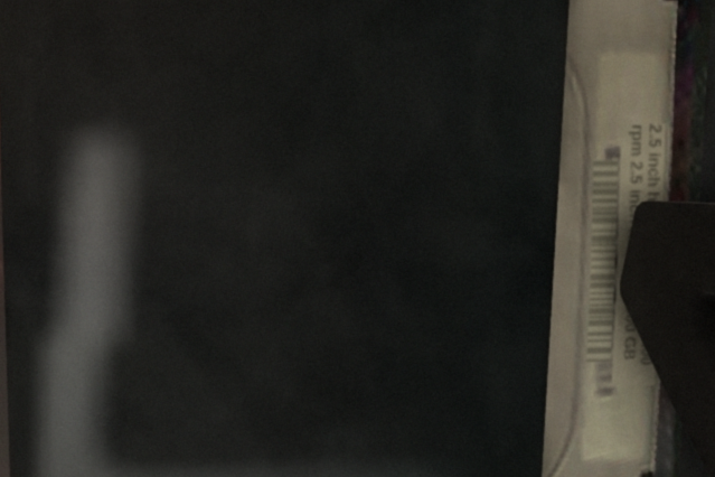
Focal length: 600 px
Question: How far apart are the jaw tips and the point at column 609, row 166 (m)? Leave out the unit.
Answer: 0.050

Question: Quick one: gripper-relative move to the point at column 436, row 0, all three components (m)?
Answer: right 0.023, then up 0.032, then forward 0.012

